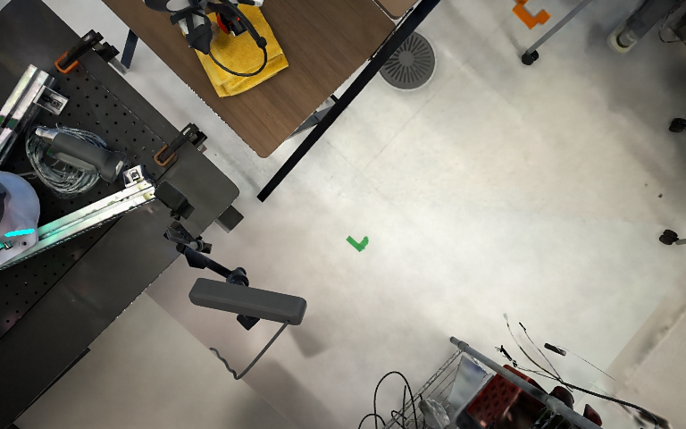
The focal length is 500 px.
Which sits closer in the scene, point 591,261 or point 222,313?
point 222,313

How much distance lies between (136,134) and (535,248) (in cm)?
155.1

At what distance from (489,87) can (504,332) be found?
963 mm

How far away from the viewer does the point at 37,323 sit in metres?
1.004

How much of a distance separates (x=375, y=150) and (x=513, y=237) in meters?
0.641

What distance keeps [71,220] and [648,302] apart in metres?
2.105

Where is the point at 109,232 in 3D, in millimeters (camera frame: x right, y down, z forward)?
(-478, 37, 1025)

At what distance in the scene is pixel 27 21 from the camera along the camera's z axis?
1.011 metres

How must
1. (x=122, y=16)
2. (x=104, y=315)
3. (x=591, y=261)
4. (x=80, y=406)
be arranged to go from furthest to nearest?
(x=591, y=261), (x=80, y=406), (x=122, y=16), (x=104, y=315)

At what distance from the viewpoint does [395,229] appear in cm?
190.1

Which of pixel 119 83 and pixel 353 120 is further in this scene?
pixel 353 120

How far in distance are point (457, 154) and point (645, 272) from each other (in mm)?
924

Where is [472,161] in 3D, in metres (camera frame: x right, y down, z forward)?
(0.506, -0.207, 1.952)

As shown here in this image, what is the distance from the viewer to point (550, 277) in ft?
6.519

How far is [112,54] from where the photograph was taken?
1087 millimetres

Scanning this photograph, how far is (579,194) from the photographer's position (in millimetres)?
2013

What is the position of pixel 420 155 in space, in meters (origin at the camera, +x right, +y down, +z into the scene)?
(0.296, -0.224, 1.922)

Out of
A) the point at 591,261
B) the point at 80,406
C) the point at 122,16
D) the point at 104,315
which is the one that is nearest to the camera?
the point at 104,315

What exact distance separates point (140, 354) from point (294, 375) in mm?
546

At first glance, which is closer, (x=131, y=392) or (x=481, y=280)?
(x=131, y=392)

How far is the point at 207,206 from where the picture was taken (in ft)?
3.454

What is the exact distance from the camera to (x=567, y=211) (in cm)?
200.4

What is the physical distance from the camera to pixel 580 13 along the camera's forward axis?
2.033 meters
